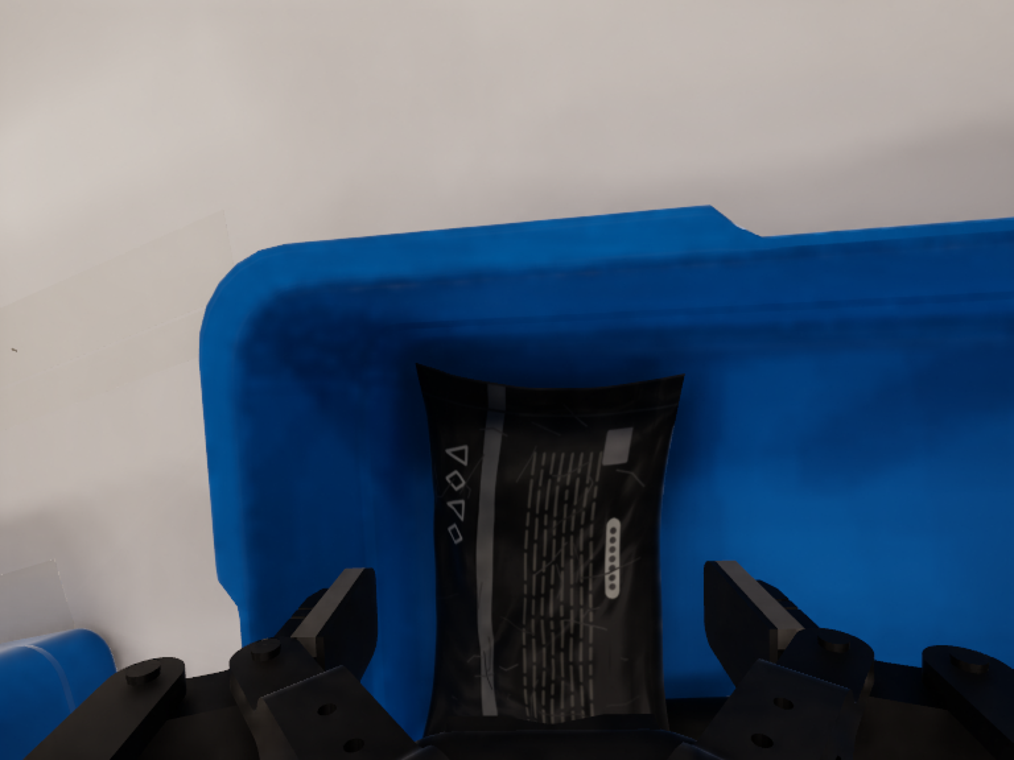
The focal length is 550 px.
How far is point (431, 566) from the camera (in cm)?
19.8
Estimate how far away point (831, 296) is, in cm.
13.6
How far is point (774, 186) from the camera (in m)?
0.168
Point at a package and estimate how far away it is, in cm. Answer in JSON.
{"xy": [573, 509], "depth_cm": 15.5}
